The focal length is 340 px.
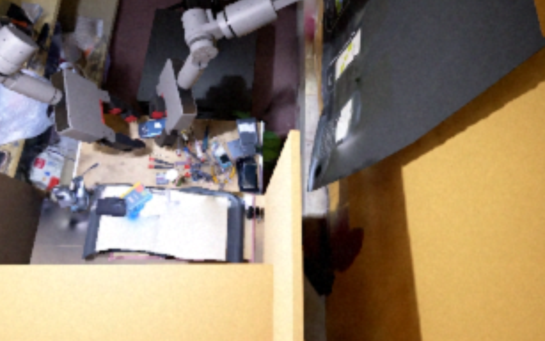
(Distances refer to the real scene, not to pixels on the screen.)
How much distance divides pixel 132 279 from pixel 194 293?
5.12 inches

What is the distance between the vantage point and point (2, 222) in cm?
84.8

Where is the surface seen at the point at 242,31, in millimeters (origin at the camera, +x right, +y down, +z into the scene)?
(-71, -325, 782)

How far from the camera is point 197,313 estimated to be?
0.722 metres

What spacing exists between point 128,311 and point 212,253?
0.278 metres

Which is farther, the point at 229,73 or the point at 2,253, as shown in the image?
the point at 229,73

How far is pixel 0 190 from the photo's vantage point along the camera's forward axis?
32.82 inches

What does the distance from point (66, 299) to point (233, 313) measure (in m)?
0.330

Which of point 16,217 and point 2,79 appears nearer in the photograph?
point 2,79

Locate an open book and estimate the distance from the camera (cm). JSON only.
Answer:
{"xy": [213, 215], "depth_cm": 97.9}

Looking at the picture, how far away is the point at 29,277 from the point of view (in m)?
0.708

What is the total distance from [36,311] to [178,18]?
1.434 meters

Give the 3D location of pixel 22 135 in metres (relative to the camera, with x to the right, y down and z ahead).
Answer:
(-0.905, -0.127, 1.265)

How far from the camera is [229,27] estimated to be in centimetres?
78.6

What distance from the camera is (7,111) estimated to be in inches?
48.29

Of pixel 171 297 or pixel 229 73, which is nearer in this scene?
pixel 171 297

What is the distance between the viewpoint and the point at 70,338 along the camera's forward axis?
68.8cm

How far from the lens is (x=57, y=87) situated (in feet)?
2.897
